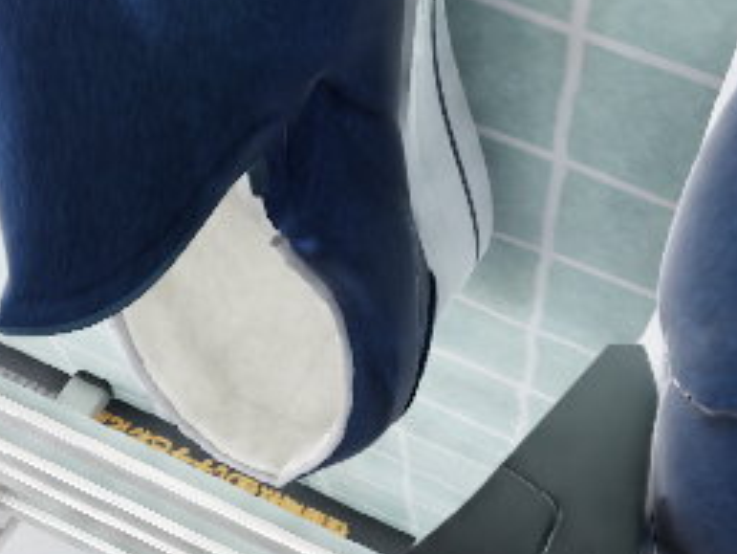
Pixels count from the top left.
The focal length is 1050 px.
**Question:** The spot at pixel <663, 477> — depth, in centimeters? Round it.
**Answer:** 7 centimeters

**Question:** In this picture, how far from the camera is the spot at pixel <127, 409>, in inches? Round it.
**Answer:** 22 inches

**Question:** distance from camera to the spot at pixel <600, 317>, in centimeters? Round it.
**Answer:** 27 centimeters

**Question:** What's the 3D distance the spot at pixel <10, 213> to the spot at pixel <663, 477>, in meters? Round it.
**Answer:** 0.10 meters

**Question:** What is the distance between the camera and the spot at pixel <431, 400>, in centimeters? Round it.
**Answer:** 37 centimeters

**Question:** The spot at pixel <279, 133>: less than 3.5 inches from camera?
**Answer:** no

